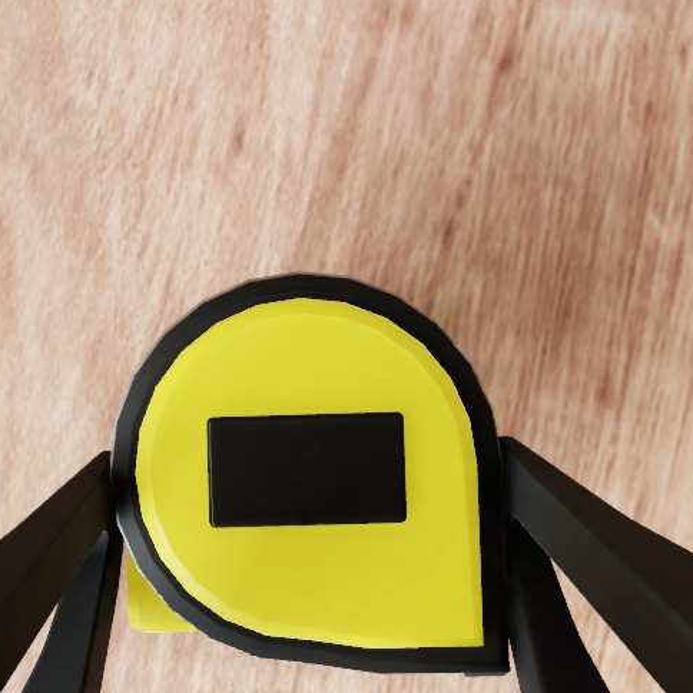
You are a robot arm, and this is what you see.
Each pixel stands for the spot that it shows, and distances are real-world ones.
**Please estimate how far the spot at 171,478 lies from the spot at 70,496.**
16 millimeters.

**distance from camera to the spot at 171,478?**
107 millimeters.

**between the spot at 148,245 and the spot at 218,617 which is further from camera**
The spot at 148,245.

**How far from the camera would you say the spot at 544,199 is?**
176 millimeters.

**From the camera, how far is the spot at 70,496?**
99 millimeters.

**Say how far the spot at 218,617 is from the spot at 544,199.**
126 millimeters.

